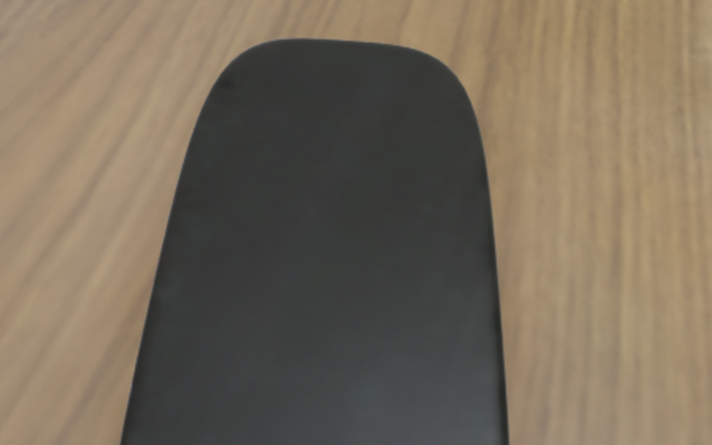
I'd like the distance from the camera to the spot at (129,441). About 14.9 cm
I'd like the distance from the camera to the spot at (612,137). About 24.9 cm
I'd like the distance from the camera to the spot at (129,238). About 22.2 cm
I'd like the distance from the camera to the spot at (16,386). About 19.4 cm
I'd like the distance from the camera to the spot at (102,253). About 21.8 cm
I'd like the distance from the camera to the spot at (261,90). About 20.7 cm
